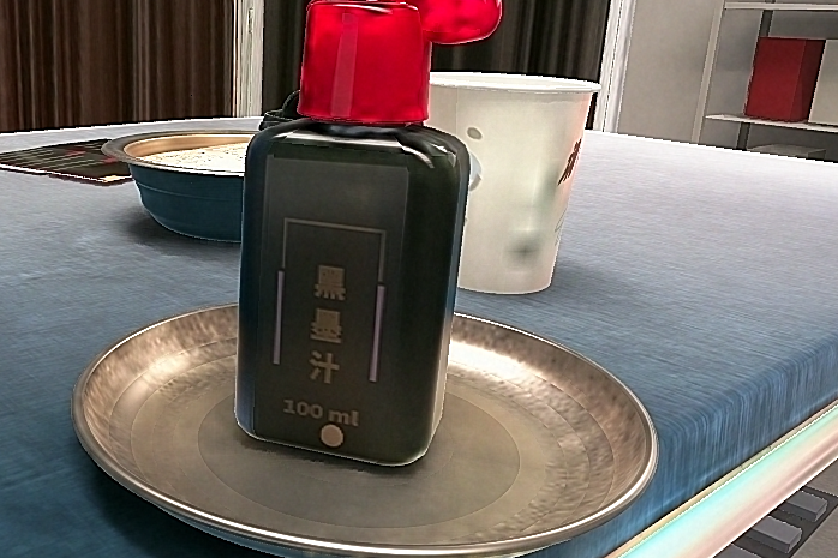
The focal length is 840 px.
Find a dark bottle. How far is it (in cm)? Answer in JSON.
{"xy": [337, 210], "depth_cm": 17.9}
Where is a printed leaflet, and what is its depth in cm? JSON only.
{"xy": [102, 166], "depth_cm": 54.8}
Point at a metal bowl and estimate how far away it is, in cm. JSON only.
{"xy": [192, 199], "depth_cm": 37.1}
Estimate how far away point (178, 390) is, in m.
0.231
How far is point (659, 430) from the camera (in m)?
0.225
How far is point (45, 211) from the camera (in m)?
0.432
